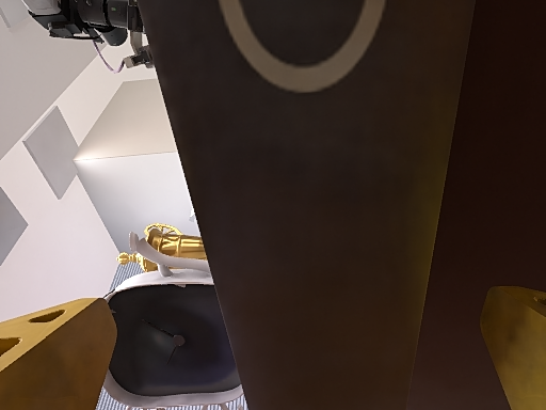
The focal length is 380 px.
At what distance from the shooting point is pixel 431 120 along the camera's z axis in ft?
0.170

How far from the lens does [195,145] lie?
0.181 feet

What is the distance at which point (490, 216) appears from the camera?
143 mm

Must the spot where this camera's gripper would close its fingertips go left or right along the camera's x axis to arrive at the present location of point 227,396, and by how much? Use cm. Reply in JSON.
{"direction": "left", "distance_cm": 5.9}

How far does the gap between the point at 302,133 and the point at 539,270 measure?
0.167 meters

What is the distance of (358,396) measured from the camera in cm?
9.0

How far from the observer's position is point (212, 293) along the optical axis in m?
0.434

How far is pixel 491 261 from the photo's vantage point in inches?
6.39

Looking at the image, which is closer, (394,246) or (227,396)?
(394,246)

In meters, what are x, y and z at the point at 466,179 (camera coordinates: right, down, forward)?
(0.067, -0.009, 0.130)

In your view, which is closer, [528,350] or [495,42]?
[528,350]

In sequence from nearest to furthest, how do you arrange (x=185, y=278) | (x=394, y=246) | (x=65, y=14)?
(x=394, y=246)
(x=185, y=278)
(x=65, y=14)

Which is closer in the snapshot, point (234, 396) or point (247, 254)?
point (247, 254)

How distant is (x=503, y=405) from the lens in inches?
11.24

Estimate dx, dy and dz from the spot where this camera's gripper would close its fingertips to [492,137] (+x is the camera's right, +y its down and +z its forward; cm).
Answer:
(6.4, -4.8, 2.3)

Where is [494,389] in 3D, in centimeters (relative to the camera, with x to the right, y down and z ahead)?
(15.4, 12.8, 26.3)

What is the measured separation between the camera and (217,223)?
63 mm

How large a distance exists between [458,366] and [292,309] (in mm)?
214

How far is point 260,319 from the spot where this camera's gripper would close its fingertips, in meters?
0.021

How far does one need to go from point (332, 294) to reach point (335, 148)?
0.098 feet

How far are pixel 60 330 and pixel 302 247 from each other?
0.054m

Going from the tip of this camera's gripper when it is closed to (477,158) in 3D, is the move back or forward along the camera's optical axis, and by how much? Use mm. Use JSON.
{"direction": "forward", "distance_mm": 29}

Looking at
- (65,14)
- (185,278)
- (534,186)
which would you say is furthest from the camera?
(65,14)

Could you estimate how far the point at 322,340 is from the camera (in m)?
0.078

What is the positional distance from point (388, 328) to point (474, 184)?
8.0 cm

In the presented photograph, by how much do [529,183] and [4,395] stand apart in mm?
156

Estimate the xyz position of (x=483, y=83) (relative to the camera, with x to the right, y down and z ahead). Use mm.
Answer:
(59, -34, 106)
